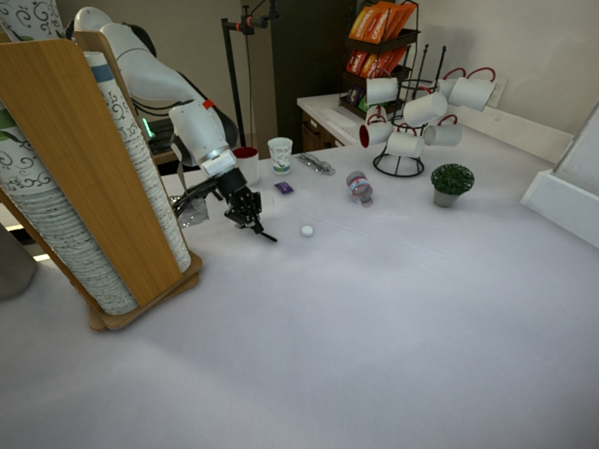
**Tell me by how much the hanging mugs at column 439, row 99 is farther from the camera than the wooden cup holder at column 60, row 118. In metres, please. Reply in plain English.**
by 0.435 m

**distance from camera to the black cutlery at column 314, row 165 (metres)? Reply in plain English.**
It's about 1.015 m away.

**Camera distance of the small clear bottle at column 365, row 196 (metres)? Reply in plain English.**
Its depth is about 0.792 m.

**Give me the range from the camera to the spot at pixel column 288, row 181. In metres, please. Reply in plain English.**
The depth is 0.956 m.

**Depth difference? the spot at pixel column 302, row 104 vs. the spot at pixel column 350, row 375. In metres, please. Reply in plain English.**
1.232 m.

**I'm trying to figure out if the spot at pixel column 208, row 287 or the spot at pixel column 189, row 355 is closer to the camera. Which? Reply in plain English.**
The spot at pixel column 189, row 355.

